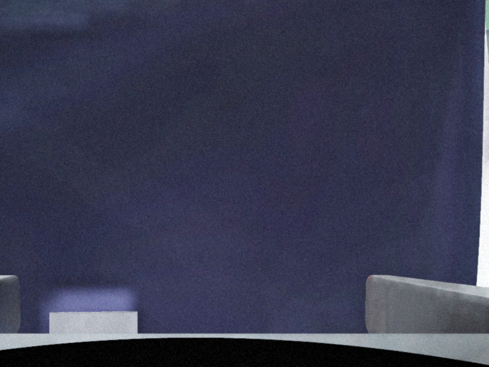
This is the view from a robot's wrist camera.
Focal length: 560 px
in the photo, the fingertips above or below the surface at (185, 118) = Below.
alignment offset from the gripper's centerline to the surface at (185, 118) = 0.1 in to the left; 1.5 in up.
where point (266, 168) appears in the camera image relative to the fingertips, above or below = Above.
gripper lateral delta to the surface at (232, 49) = 0.4 in to the right.
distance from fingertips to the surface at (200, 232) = 1.8 in.
